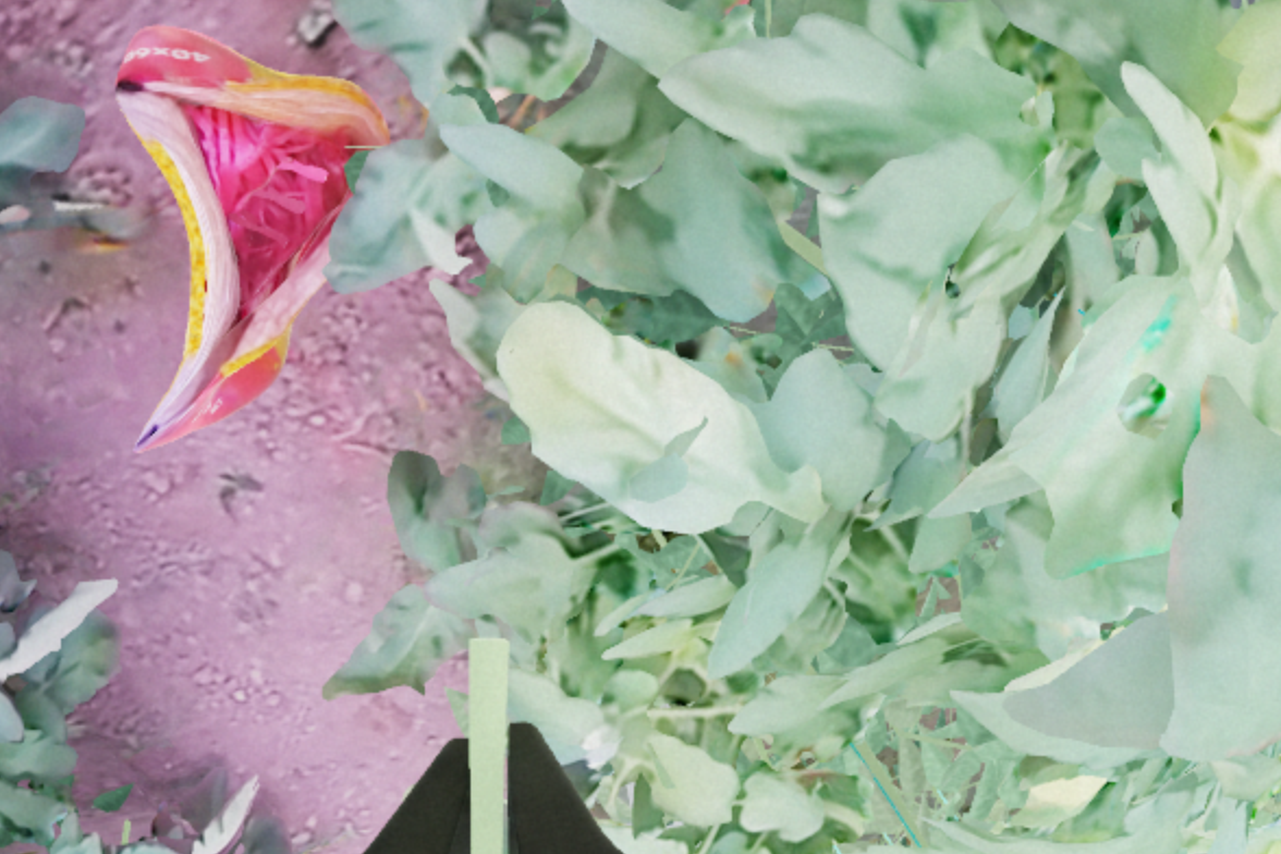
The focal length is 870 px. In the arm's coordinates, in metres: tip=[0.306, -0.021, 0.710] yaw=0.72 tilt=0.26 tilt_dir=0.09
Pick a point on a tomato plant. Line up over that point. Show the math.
Tomato plant: at (608, 399)
Where the gripper would land: (332, 93)
Error right in the picture ≈ 0.089 m
Error up in the picture ≈ -0.067 m
Picture right, in the arm's axes = (cos(yaw), sin(yaw)) = (cos(0.72), sin(0.72)) = (0.752, 0.659)
Picture up, in the arm's axes = (-sin(yaw), cos(yaw)) = (-0.659, 0.752)
Move = error right × picture right + error up × picture up = 0.089 × (0.752, 0.659) + (-0.067) × (-0.659, 0.752) = (0.111, 0.008) m
New position = tip + move = (0.306, -0.021) + (0.111, 0.008) = (0.417, -0.013) m
Distance to move = √(0.111² + 0.008²) = 0.111 m
Lined up before moving (within 0.02 m)? 0.111 ≥ 0.02, so no
